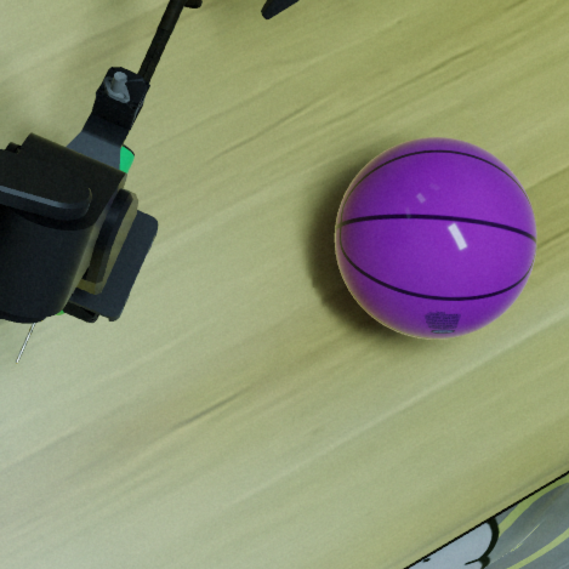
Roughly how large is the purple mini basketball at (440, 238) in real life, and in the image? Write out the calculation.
True size ≈ 13.0 cm
Opposite edges: (334, 238), (537, 238)
Size in pixels = 537 − 334 = 203 px
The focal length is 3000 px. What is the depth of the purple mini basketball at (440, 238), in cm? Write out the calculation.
Depth = focal length × true size / size in pixels = 3000 × 13.0 / 203 = 192.1 cm
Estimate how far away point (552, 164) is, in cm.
206.0
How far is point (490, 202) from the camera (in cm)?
189.5
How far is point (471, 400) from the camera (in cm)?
201.9
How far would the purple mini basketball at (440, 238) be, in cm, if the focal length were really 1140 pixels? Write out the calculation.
Depth = focal length × true size / size in pixels = 1140 × 13.0 / 203 = 73.0 cm
